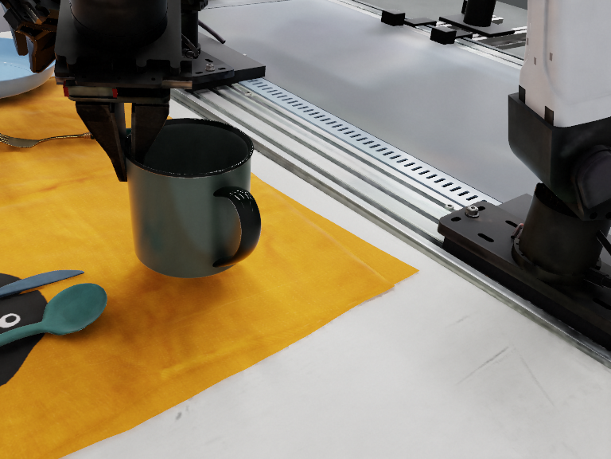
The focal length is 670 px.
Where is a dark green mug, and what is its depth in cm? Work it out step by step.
Position in the image: (219, 229)
Endpoints: (185, 117), (201, 277)
Size in the image = √((201 − 185)² + (277 − 117)²) = 161 px
True size ≈ 12.2 cm
Depth = focal length × true size ÷ size in the image = 670 × 12.2 ÷ 161 = 50.8 cm
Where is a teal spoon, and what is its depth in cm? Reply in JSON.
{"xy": [71, 315], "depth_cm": 47.0}
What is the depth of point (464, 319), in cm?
52.1
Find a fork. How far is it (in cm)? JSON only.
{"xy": [3, 137], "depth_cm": 68.7}
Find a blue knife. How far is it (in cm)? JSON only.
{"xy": [17, 286], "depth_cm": 49.2}
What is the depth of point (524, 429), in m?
0.429
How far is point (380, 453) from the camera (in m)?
0.402
